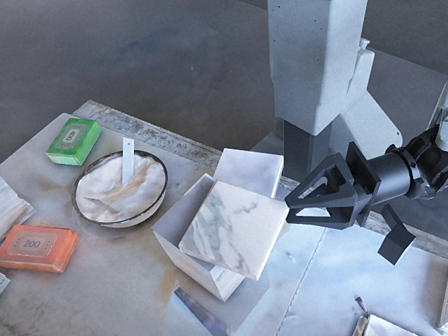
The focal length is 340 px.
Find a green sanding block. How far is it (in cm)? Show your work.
Position in the image: (80, 143)
Endpoints: (60, 163), (89, 119)
Apparent span = √((89 − 60)² + (163 − 119)²) = 53 px
Physical span ≈ 10.2 cm
Depth = focal length × physical span ÷ apparent span = 340 × 10.2 ÷ 53 = 65.4 cm
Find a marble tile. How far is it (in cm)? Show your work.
Position in the image: (244, 224)
Endpoints: (196, 213), (274, 242)
Apparent span = √((274 − 196)² + (242 − 213)²) = 83 px
Physical span ≈ 10.3 cm
Depth = focal length × physical span ÷ apparent span = 340 × 10.3 ÷ 83 = 42.2 cm
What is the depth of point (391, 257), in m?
0.388
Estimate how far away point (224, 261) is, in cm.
37.9
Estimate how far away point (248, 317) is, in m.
0.468
